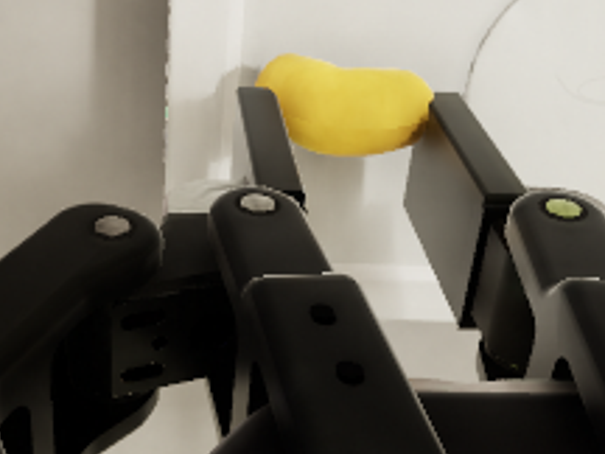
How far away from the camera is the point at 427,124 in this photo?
166 mm

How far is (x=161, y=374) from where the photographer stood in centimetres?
12.5

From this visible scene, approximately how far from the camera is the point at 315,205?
20.2cm

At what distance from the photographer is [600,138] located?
20.0 cm

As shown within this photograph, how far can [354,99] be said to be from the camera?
0.158 meters

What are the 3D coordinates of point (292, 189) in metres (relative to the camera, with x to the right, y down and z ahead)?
(-0.002, -0.005, 0.135)

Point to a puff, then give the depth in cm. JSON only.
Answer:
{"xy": [359, 96], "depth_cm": 15.9}

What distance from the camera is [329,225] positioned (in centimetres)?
20.5

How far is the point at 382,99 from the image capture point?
0.160 m

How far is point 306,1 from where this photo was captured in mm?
180
